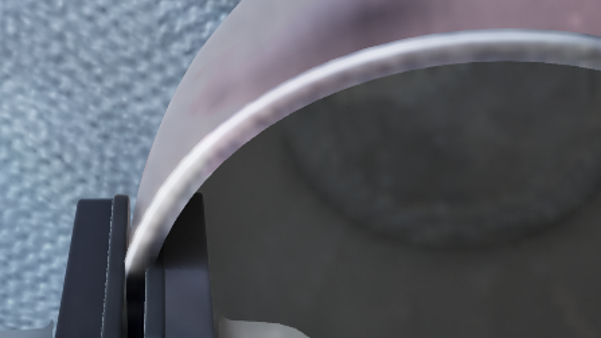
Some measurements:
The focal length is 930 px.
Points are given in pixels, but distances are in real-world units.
* **distance the spot at pixel 484,49 to the spot at pixel 155,299:** 0.04 meters
* **distance from camera to the spot at pixel 12,306:** 0.24 meters
* **3D dist the spot at pixel 457,330 to the spot at pixel 12,306:** 0.12 meters
* **spatial distance the spot at pixel 77,179 to the spot at pixel 370,174:** 0.08 meters
